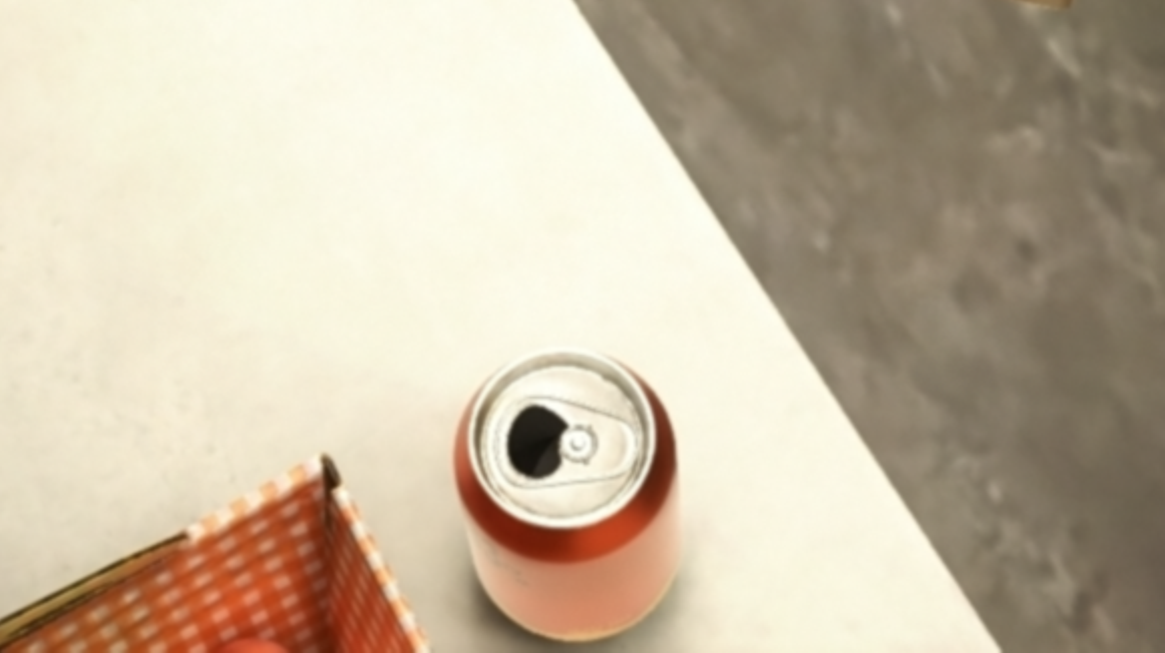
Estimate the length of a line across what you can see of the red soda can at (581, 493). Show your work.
Actual size ≈ 6.4 cm
Edge pixels: (461, 503), (679, 485)
Size in the image = √((679 − 461)² + (503 − 485)²) = 219 px
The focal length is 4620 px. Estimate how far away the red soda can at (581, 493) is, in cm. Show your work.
Depth = focal length × actual size / size in the image = 4620 × 6.4 / 219 = 135.0 cm
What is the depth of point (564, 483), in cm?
133.3
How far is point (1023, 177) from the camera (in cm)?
240.5
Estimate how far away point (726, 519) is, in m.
1.448
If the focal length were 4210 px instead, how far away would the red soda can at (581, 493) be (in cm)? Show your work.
Depth = focal length × actual size / size in the image = 4210 × 6.4 / 219 = 123.0 cm
